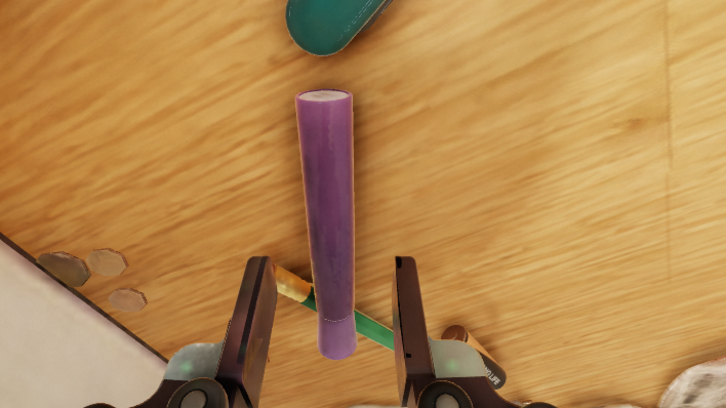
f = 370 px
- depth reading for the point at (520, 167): 6 inches.
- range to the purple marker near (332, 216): 5 inches.
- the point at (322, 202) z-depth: 5 inches.
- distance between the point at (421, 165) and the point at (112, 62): 4 inches.
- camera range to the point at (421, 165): 6 inches.
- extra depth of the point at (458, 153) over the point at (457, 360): 2 inches.
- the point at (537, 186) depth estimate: 6 inches.
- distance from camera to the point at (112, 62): 5 inches.
